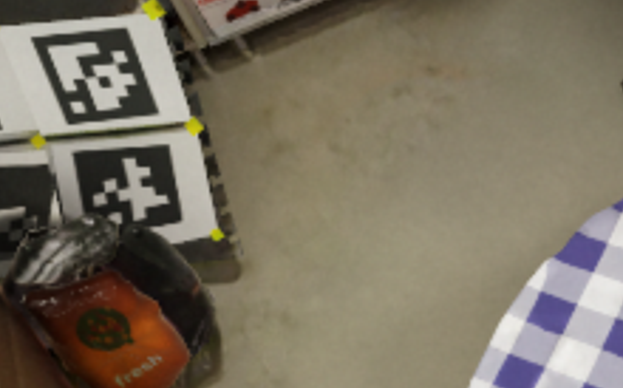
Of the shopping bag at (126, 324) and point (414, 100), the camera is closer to the shopping bag at (126, 324).
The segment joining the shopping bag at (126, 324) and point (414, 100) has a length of 0.7 metres.
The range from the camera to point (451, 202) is 2.4 metres.
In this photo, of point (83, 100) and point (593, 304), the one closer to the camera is point (593, 304).
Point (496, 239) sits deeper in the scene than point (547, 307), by 0.9 metres.
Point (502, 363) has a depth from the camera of 1.4 metres.
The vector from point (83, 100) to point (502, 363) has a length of 1.1 metres.
